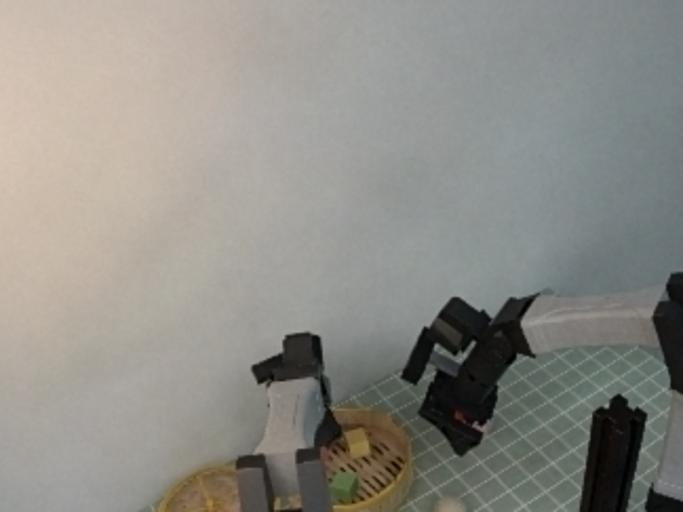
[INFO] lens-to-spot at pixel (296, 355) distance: 99.5 centimeters.
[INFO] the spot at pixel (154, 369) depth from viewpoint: 109.1 centimeters.
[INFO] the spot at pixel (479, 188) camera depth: 130.2 centimeters.
